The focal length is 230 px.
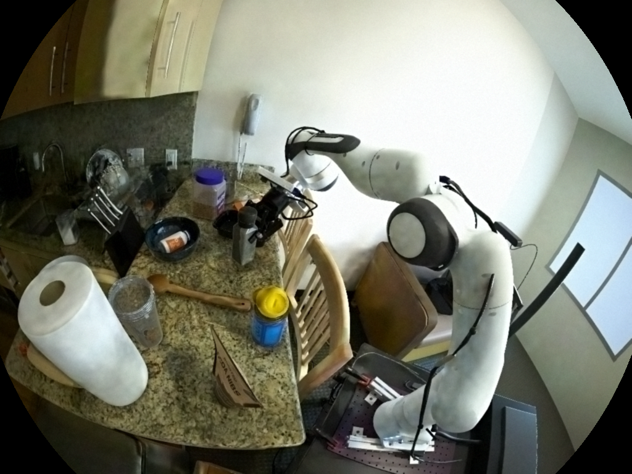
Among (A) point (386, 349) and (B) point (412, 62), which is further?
(A) point (386, 349)

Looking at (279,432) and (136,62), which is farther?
(136,62)

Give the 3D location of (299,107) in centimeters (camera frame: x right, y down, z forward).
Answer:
(-8.3, -65.8, 104.9)

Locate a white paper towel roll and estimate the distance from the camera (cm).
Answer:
[96,349], 19.2 cm

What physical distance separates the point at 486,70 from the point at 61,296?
207.5 centimetres

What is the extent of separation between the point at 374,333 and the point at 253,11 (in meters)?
2.096

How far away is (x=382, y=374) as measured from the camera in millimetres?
723

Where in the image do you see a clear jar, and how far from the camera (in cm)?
(203, 204), 80.7 cm

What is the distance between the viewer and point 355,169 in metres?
0.450

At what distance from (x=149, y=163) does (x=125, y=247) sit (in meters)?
0.717

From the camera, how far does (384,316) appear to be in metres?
1.479

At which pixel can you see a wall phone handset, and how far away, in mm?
(247, 124), 984 mm

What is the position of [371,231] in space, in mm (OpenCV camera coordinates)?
(392, -42, 1616)

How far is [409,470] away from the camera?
0.408 metres

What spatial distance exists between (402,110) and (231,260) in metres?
1.180

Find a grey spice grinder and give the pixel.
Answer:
(239, 243)

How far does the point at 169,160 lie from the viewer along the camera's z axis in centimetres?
103.3

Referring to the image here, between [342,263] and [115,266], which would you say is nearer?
[115,266]

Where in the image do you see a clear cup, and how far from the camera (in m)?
(137, 317), 0.312 m

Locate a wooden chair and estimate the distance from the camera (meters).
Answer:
(313, 244), 0.803 meters

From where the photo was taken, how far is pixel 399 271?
4.594 feet

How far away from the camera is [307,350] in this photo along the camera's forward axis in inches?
28.74

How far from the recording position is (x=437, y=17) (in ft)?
2.533
